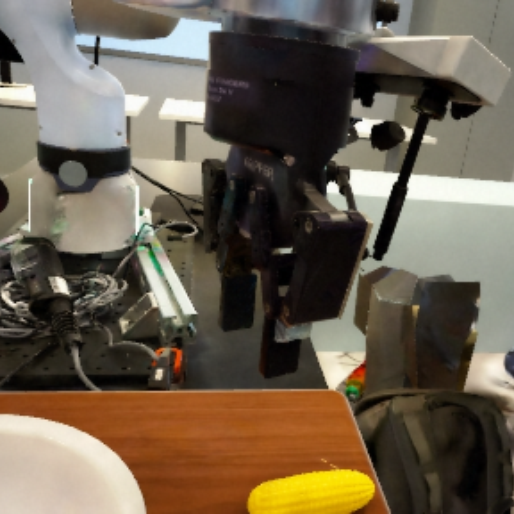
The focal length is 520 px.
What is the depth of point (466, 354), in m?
1.446
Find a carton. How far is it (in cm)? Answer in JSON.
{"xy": [420, 341], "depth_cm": 126.9}
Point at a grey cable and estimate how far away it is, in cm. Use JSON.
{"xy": [20, 329], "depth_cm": 58.0}
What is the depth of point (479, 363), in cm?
212.4
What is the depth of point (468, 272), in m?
2.047
